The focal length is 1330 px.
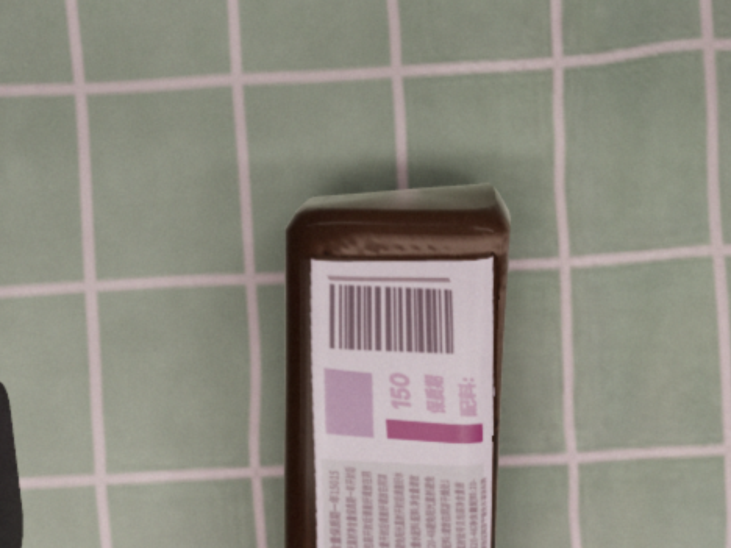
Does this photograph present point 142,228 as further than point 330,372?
Yes

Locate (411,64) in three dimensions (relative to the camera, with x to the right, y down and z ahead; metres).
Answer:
(0.011, -0.051, 0.326)

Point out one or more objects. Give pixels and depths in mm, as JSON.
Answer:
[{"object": "dark brown bottle", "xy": [397, 264], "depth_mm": 286}]

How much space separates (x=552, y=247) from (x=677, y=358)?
4.2cm

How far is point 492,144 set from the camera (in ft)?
1.077

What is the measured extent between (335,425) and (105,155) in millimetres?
93

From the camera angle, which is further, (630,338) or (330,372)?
(630,338)

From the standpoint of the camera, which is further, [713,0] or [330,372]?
[713,0]

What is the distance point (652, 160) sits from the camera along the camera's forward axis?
32.9 cm

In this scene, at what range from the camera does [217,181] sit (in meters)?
0.330

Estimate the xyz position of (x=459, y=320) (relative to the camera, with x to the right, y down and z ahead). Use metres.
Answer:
(0.020, 0.010, 0.288)

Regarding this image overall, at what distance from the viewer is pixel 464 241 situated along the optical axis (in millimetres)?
286

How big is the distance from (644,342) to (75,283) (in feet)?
0.468

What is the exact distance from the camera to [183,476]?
0.340 m

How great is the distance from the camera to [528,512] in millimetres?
341

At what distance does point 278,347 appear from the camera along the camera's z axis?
335mm

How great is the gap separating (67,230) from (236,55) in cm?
6.1

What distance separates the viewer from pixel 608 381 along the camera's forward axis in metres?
0.336
